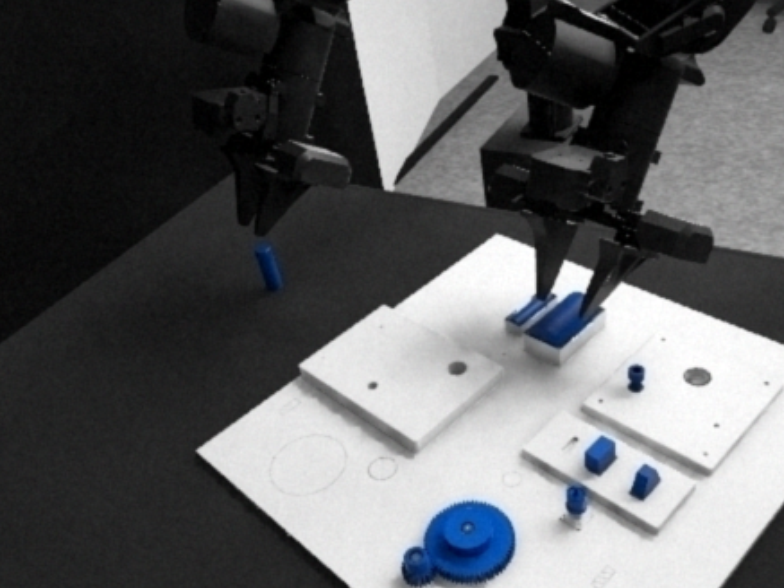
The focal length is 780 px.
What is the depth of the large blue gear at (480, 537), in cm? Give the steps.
Physical span ≈ 6.0 cm
Edge pixels: (433, 561), (511, 522)
Span in the image = √((511 − 433)² + (561 − 522)²) = 87 px
Depth = focal length × physical span / span in the image = 780 × 6.0 / 87 = 53.8 cm
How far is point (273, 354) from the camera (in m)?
0.741
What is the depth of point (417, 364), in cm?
66.9
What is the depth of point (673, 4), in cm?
55.0
